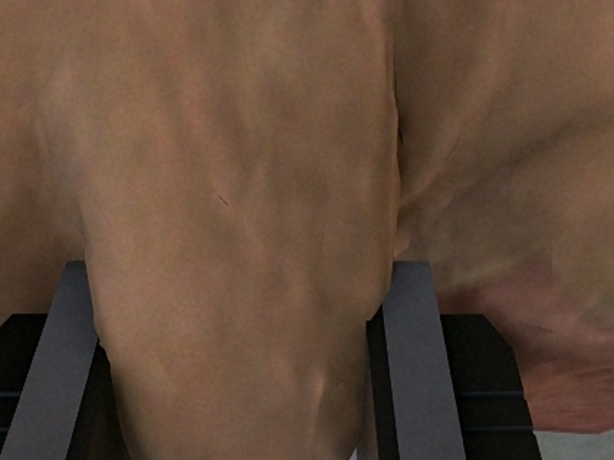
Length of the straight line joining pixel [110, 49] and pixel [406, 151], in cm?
3.4
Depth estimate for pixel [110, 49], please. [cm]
7.6
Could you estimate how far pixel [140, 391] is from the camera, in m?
0.084
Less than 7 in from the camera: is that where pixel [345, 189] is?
yes
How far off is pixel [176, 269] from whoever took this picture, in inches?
3.1
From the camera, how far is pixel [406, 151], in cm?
9.8
